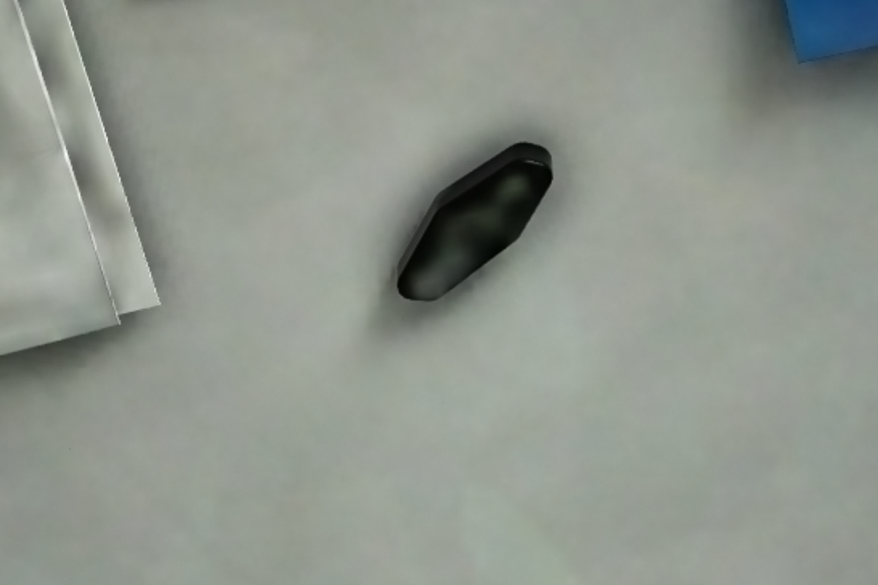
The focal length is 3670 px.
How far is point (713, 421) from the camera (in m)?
0.673
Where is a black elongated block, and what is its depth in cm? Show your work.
Position in the image: (457, 211)
Edge pixels: (397, 277), (551, 160)
Size in pixels = sqrt((551 - 397)^2 + (277 - 160)^2) = 193 px
Real size: about 3.5 cm
Depth = focal length * real size / size in pixels = 3670 * 3.5 / 193 = 66.6 cm
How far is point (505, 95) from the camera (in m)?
0.638
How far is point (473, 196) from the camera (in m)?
0.637
